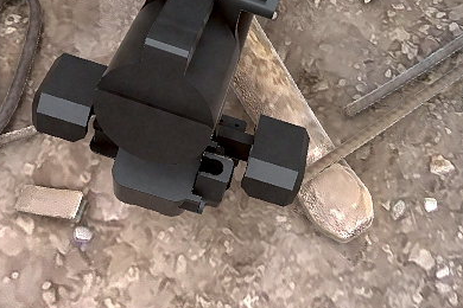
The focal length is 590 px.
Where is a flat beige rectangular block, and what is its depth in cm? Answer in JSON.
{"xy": [59, 204], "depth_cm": 49.5}
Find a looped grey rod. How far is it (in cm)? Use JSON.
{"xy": [35, 6], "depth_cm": 50.9}
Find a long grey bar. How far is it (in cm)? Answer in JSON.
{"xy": [436, 59], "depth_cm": 53.1}
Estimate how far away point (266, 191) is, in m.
0.394
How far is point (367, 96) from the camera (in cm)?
52.1
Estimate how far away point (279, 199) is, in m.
0.398
